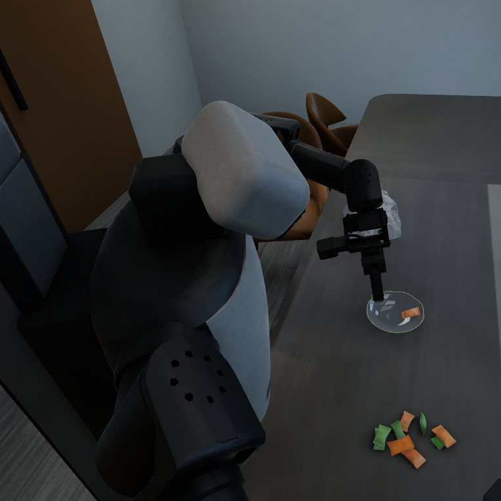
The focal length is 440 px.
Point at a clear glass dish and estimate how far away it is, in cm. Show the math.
Location: (389, 323)
Edge pixels: (366, 312), (423, 312)
Size in the image = 423 − 366 = 57 px
Real size ≈ 15.4 cm
Depth = focal length × real size ÷ size in the image = 440 × 15.4 ÷ 57 = 118.9 cm
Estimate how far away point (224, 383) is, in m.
0.388
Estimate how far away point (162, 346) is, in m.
0.379
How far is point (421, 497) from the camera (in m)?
0.859
